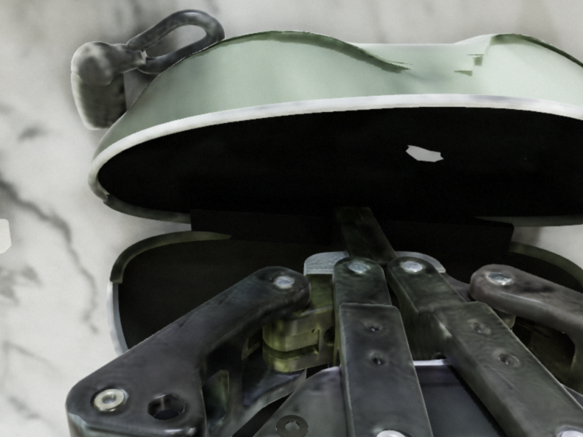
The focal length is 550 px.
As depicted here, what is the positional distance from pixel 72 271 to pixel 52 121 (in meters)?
0.05

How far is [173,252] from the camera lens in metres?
0.18

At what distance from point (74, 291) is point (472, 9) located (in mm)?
161

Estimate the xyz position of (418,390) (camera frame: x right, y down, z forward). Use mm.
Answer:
(19, 26, 86)

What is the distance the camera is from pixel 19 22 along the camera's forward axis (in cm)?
15.8

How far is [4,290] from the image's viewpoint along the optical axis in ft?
0.61

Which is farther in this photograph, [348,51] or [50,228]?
[50,228]

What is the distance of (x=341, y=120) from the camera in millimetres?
172

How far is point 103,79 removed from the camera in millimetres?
148

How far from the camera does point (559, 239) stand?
0.652 ft

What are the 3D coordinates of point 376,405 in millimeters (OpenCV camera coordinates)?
(13, 28, 82)

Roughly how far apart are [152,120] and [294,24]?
6.6 cm

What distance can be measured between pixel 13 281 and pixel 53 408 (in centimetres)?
5.5

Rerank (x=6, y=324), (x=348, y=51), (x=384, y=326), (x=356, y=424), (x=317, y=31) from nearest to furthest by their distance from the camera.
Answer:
1. (x=356, y=424)
2. (x=384, y=326)
3. (x=348, y=51)
4. (x=317, y=31)
5. (x=6, y=324)

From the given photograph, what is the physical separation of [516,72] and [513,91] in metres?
0.01

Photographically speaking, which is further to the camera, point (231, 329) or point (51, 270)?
point (51, 270)

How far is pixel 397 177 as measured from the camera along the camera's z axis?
0.590 feet

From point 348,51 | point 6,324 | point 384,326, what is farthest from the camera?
point 6,324

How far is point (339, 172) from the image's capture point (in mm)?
178

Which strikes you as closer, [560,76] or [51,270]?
[560,76]

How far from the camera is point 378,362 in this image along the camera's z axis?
9.3 cm

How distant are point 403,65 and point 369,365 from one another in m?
0.06

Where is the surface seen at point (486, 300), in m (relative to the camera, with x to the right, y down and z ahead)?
(0.043, 0.018, 0.124)
